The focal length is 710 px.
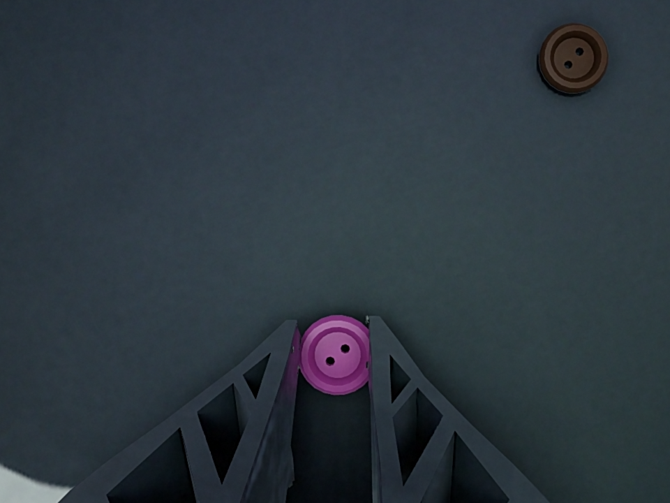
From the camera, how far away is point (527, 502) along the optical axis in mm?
60

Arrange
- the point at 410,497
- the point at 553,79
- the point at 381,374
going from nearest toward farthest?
the point at 410,497 < the point at 381,374 < the point at 553,79

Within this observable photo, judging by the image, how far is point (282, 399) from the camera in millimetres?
81

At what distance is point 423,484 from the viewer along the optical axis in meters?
0.064

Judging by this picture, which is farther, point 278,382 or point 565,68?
point 565,68

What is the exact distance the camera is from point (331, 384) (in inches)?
3.98

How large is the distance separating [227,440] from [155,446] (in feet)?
0.047

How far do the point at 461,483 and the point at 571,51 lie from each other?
7.5cm

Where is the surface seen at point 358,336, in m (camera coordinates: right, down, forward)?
(0.003, 0.012, 0.101)

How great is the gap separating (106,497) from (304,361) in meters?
0.041

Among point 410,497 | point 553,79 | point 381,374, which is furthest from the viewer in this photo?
point 553,79

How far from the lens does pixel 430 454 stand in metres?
0.068

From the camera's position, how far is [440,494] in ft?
0.232

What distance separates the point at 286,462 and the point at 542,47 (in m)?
0.076

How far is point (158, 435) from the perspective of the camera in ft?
0.236

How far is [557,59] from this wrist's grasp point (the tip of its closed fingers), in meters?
0.061

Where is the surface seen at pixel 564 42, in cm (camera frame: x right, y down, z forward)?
(3.8, -3.4, 11.5)

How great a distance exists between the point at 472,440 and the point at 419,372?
0.049 feet

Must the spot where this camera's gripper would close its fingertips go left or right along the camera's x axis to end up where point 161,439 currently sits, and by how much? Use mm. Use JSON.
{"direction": "left", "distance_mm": 18}

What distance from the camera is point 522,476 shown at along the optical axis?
0.063 metres

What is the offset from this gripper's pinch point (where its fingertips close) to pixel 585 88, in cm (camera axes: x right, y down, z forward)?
(4.0, -4.3, 1.1)

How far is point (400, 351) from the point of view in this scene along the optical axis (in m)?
0.088

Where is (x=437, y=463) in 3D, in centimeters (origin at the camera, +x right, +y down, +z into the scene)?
(1.0, 2.0, 6.7)

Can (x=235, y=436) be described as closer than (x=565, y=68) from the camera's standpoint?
Yes

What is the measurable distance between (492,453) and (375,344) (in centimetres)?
2.5

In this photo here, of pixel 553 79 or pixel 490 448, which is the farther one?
pixel 553 79
